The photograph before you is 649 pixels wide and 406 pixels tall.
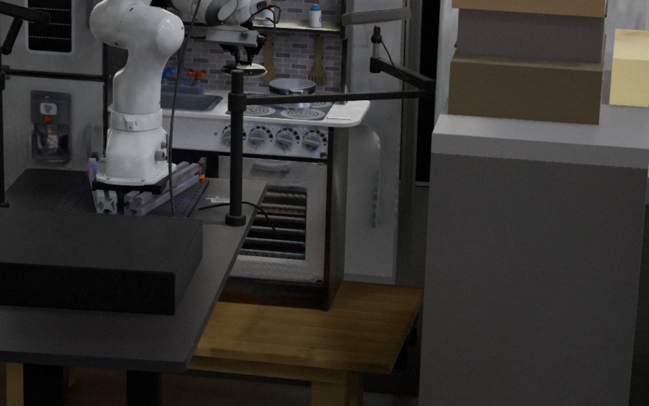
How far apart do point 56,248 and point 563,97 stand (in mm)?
1143

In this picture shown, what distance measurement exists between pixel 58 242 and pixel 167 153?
65.7cm

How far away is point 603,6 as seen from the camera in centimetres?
416.9

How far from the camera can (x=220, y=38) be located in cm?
492.8

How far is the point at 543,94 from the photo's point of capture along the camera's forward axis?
421.3 centimetres

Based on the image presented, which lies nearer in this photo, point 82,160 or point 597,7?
point 597,7

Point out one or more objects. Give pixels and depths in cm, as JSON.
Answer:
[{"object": "wooden utensil", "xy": [317, 74], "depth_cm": 523.0}, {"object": "white shaker", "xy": [317, 19], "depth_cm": 508.4}, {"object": "carton", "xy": [569, 87], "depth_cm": 420.0}, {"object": "sink basin", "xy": [198, 101], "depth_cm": 521.2}]

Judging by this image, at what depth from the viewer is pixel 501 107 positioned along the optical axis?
13.897 feet

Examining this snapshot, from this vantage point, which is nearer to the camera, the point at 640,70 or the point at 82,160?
the point at 640,70

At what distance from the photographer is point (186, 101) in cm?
521.7

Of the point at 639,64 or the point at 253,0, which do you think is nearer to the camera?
the point at 639,64

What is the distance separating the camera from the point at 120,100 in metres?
4.475

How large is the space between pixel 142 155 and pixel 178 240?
501 millimetres

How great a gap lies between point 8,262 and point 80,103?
130.4cm

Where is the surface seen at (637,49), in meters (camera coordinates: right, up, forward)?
(0.720, 0.353, 4.460)

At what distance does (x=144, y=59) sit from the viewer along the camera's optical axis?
14.489ft

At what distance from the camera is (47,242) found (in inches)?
155.68

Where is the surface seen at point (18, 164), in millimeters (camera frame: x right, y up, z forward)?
(-812, 102, 5153)
